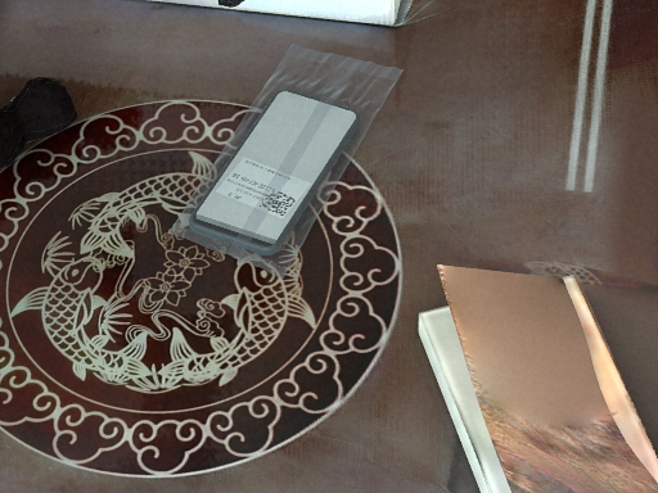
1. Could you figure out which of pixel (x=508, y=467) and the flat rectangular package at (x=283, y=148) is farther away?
Farther: the flat rectangular package at (x=283, y=148)
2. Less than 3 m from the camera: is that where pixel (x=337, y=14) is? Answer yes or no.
Yes.
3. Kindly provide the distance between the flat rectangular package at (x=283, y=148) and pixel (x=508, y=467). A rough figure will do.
Just about 0.4 m.
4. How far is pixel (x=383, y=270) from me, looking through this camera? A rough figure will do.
Maybe 1.8 m.
